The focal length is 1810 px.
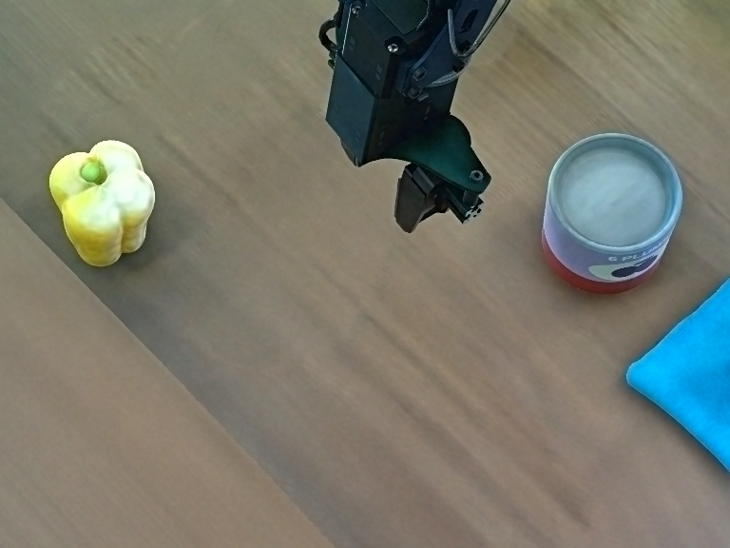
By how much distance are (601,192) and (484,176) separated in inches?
6.13

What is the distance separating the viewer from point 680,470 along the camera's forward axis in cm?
89.1

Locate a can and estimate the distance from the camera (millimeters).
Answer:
(609,205), 896 millimeters

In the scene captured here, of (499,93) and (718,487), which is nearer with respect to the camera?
(718,487)

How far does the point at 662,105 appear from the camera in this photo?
3.194ft

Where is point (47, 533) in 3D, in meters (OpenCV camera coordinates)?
(-0.132, 0.107, 0.747)

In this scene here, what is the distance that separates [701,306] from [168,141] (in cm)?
29.4

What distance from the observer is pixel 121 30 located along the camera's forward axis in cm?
99.4

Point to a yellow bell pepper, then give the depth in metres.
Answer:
[95,219], 0.902 metres

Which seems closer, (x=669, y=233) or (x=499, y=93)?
(x=669, y=233)

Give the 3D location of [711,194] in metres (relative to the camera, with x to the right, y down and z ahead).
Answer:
(0.183, -0.042, 0.952)

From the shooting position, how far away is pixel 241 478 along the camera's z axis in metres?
0.756

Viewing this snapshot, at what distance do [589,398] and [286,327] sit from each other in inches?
6.20

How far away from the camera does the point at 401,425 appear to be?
2.954 ft

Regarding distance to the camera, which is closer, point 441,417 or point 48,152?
point 441,417

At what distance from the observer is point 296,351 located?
91.7 cm

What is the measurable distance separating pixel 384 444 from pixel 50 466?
0.198m

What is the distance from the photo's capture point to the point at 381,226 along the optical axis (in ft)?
3.100

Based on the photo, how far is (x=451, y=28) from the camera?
0.675 m
